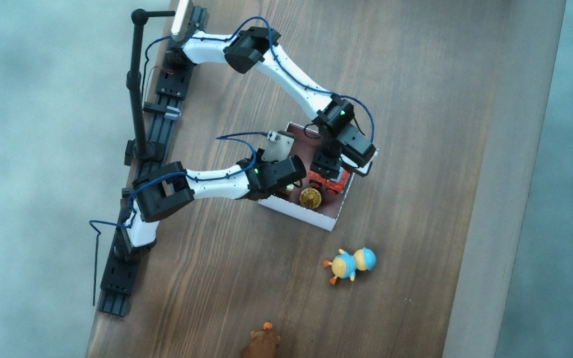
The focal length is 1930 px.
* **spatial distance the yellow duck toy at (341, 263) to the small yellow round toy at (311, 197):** 0.2 meters.
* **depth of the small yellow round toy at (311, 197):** 4.5 meters.
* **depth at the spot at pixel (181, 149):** 4.6 meters.
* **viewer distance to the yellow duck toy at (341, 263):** 4.5 meters.
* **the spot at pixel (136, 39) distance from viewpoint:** 3.9 meters.
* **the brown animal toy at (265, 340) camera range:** 4.4 meters.
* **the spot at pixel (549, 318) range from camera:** 5.3 meters.
